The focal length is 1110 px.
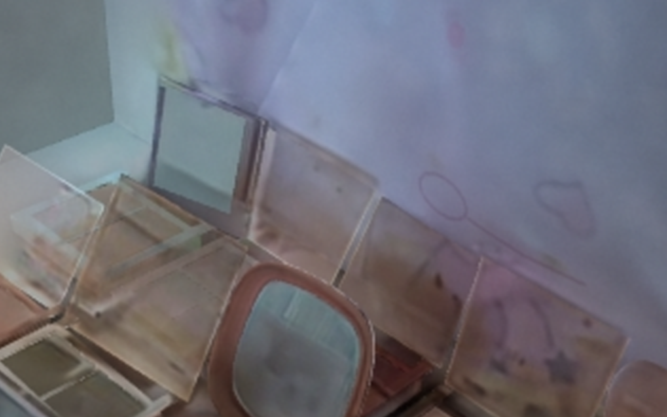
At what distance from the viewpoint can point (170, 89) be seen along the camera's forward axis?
0.571 metres

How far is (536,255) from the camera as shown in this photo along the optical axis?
1.331ft

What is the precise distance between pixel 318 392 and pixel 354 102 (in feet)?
0.396

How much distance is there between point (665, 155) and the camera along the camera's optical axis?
310 millimetres

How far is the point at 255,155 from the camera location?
0.534m

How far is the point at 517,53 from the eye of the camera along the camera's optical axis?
0.336 m

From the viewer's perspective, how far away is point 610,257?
1.182 ft

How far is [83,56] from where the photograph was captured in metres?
0.624

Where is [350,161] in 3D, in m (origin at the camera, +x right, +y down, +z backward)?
(0.008, -0.021, -0.497)

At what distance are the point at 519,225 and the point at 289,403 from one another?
0.378ft

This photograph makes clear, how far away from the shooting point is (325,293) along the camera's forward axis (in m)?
0.426

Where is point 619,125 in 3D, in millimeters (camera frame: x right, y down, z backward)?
(82, -24, -313)
